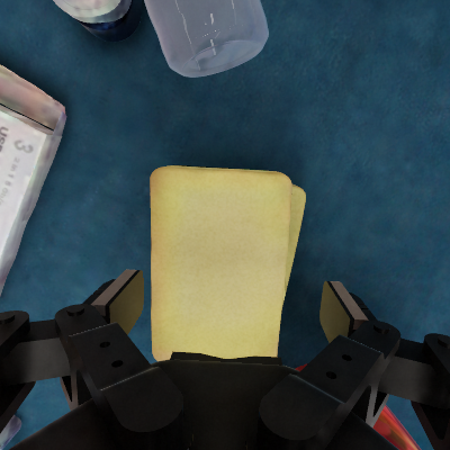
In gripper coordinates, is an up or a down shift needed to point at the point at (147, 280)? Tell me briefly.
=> Shift down.
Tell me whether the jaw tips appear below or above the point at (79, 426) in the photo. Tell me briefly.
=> The jaw tips appear above the point at (79, 426) in the photo.
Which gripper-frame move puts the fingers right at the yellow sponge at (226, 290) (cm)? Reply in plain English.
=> 0.4 centimetres to the left, 0.7 centimetres down and 1.3 centimetres forward, gripper frame.
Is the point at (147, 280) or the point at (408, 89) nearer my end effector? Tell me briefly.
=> The nearer one: the point at (147, 280).
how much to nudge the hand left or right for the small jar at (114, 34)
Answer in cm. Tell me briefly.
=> Approximately 6.9 centimetres to the left.
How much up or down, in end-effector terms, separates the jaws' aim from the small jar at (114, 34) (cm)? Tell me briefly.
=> Go 13.1 centimetres up.
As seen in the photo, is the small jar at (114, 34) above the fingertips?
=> Yes.
